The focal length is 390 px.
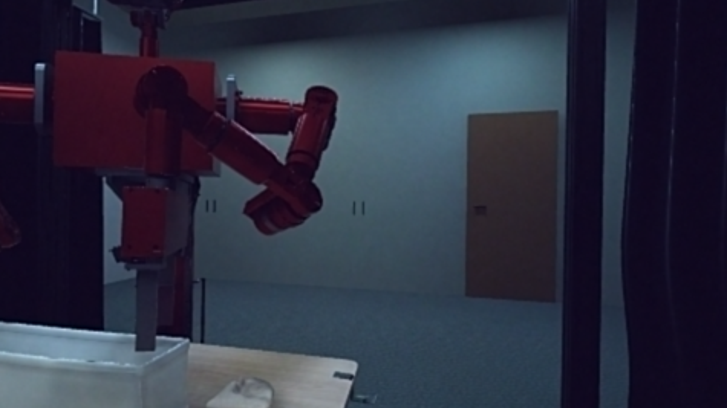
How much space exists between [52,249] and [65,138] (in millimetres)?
1179

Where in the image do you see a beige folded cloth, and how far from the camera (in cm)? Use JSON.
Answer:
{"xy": [248, 405], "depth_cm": 49.7}

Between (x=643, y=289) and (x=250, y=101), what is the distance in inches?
65.65

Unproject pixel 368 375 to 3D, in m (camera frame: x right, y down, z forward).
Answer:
(0.004, 0.981, 2.218)

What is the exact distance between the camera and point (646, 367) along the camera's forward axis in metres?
1.682

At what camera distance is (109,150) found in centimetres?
71.3

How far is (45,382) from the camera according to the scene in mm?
438

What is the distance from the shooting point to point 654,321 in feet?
5.317

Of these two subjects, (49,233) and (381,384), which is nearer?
(49,233)

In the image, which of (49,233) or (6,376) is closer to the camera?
(6,376)

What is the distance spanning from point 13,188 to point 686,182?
279.3cm

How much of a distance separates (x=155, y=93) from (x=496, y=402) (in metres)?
2.112

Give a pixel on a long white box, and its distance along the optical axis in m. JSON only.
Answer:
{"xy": [80, 402], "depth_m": 0.434}

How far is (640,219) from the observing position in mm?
1669

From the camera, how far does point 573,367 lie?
4.109 feet

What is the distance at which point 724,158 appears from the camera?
131.0 centimetres

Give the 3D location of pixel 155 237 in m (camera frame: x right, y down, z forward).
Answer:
(-0.222, 0.035, 0.382)

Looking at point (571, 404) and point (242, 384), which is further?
point (571, 404)

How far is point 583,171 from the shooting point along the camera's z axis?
1.259 meters
